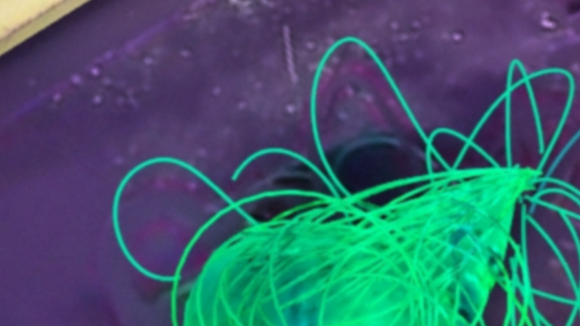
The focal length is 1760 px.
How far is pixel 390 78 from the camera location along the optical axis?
0.592m

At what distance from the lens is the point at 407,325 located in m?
0.535

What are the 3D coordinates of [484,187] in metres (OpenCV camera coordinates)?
(0.061, 0.008, 0.550)

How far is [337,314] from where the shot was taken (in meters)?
0.536

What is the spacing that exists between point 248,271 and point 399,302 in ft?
0.159

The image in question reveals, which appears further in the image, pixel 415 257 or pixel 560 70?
pixel 560 70

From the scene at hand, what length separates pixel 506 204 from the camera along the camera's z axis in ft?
1.828

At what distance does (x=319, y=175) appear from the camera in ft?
1.898

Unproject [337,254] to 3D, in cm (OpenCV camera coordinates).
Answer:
(1.5, 2.8, 54.8)

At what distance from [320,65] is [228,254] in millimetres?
80

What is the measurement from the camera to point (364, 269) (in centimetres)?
54.4

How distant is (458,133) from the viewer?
581 mm

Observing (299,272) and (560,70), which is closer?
(299,272)

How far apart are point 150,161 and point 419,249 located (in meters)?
0.099

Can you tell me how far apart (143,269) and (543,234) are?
129mm

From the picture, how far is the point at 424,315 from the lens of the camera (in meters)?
0.529
